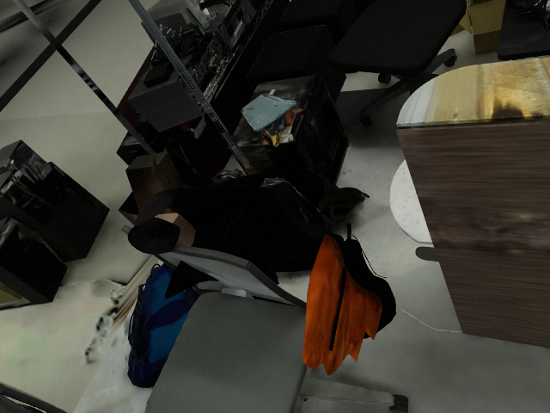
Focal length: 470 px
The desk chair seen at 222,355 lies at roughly 139 centimetres from the camera.
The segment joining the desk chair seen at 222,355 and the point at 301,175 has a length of 93 centimetres.
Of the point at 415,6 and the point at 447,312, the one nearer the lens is the point at 447,312.
